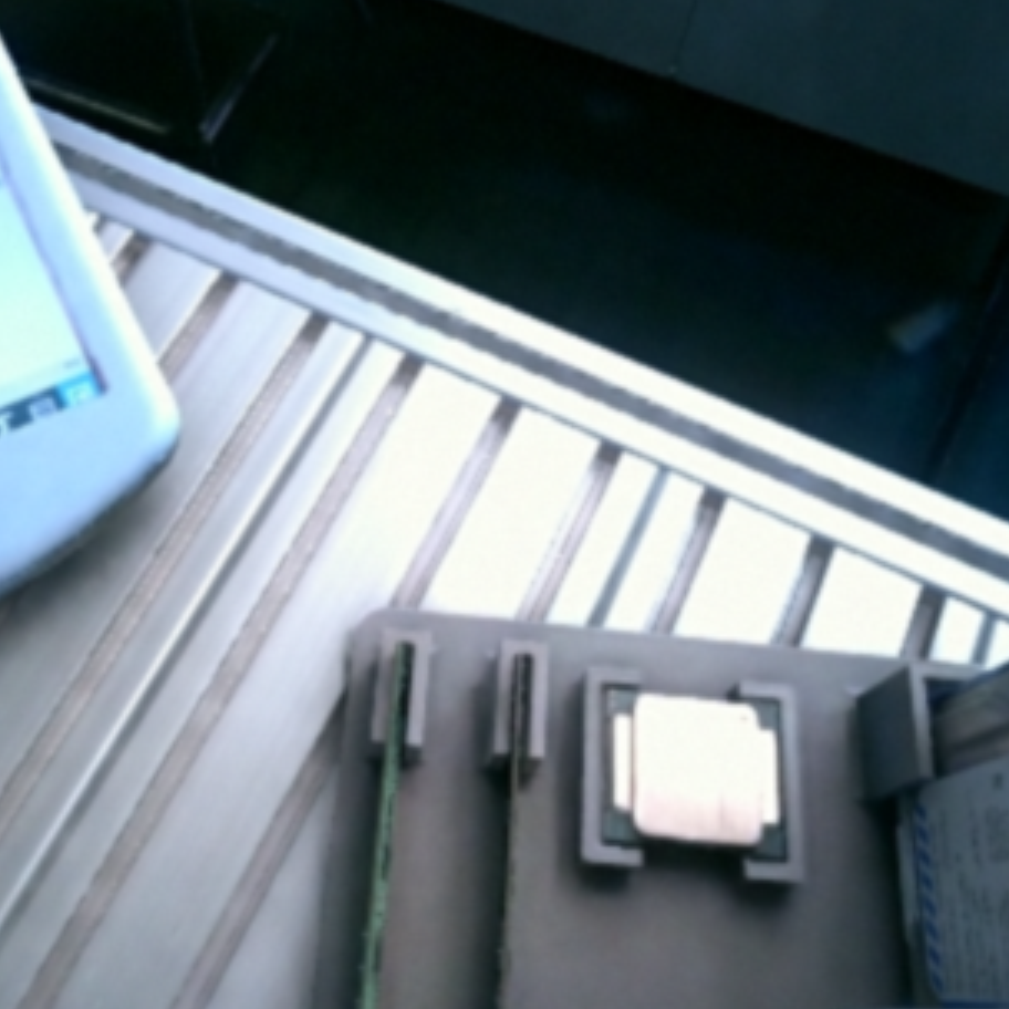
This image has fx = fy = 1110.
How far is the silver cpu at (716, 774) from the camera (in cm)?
32.8
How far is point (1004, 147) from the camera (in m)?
1.39
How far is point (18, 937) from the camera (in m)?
0.33
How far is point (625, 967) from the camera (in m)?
0.32
